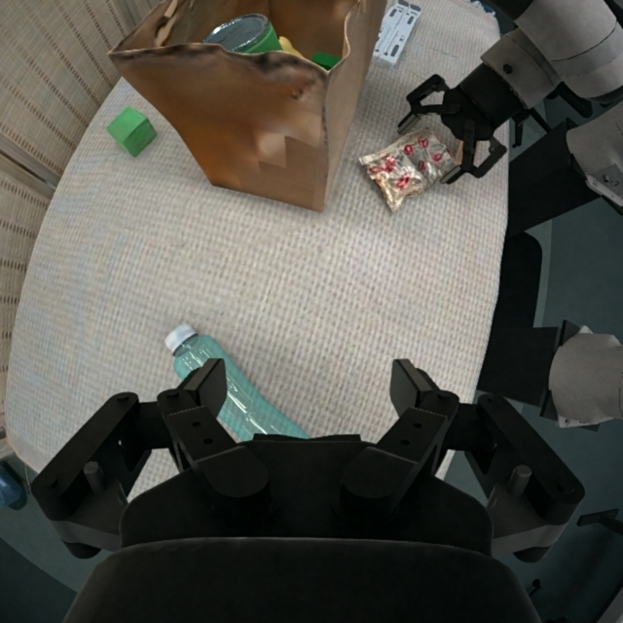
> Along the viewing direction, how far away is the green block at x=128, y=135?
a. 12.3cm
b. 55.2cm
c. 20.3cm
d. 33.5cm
d
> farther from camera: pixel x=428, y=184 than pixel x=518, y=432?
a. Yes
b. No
a
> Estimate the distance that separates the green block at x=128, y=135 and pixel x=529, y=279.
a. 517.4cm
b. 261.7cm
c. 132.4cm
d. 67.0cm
c
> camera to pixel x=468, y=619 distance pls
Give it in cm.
1.5cm
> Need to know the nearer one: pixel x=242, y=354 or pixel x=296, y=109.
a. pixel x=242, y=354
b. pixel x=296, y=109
b
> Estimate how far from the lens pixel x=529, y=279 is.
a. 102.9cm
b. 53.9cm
a
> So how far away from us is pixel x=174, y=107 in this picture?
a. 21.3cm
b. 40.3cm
a
